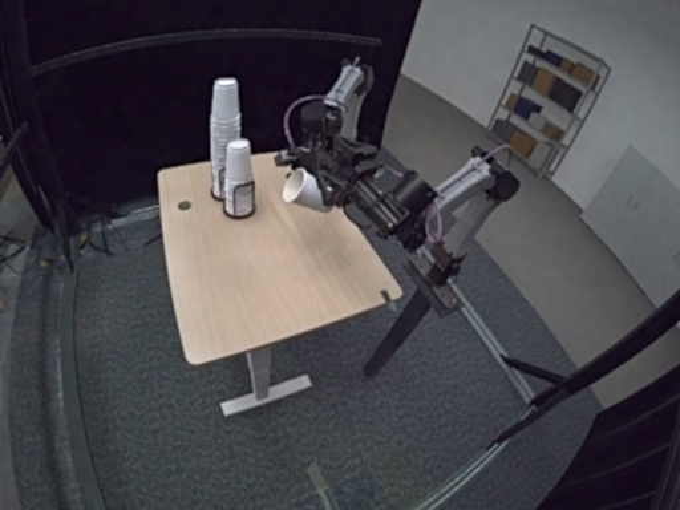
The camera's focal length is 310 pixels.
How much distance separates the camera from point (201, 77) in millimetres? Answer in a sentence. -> It's 1732 mm away.
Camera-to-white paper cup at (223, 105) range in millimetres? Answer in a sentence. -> That's 749 mm.
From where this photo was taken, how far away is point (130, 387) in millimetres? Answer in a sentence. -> It's about 1111 mm away.
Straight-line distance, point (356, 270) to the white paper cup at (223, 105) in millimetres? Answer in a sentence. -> The distance is about 603 mm.
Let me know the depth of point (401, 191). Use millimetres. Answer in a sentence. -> Point (401, 191) sits about 524 mm away.
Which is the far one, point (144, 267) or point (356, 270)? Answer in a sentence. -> I'd go with point (144, 267).
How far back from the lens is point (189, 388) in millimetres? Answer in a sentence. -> It's 1194 mm away.
